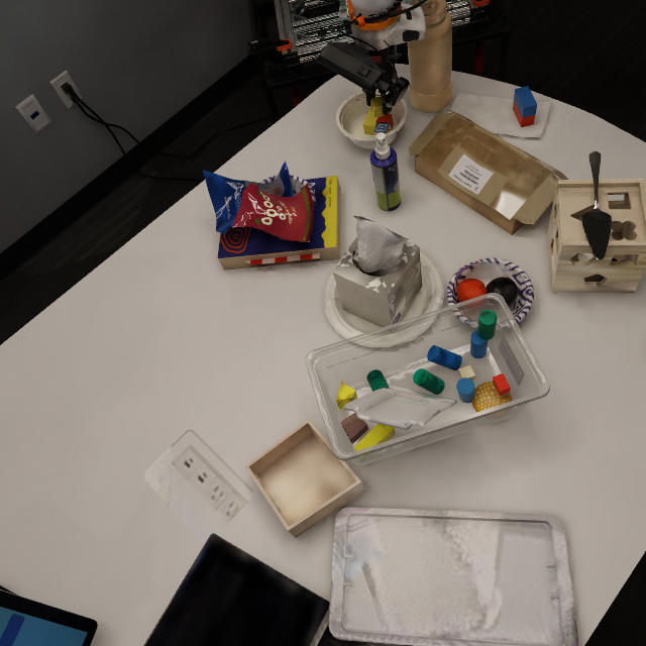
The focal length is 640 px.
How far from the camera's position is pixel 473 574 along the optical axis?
95.0cm

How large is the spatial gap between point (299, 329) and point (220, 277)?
0.217 m

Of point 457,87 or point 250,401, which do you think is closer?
point 250,401

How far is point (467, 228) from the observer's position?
4.167 ft

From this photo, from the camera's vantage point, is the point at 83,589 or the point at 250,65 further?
the point at 250,65

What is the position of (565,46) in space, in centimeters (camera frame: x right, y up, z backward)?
(96.9, 110.2, -256.8)

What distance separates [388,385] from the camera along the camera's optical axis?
109.3cm

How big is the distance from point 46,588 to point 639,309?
111.0cm

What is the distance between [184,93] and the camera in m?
2.603

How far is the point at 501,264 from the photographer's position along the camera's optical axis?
1.175 m

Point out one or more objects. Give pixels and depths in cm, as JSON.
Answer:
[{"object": "white plastic bin lid", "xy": [500, 579], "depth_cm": 94.1}, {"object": "blue cylinder", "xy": [454, 358], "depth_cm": 109.9}, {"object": "brown cardboard box", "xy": [480, 179], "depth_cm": 125.2}, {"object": "small open wooden box", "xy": [299, 475], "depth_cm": 107.5}, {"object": "gray tissue box", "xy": [385, 289], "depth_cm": 107.7}]

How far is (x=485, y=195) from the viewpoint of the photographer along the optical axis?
4.067 ft

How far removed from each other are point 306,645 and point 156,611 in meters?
0.249

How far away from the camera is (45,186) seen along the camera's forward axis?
2390mm

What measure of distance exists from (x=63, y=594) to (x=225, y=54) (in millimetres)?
2221

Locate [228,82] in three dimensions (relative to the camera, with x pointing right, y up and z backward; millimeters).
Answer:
(-400, 1021, -2726)

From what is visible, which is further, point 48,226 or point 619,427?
point 48,226

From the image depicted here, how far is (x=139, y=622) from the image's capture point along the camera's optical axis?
3.305 ft
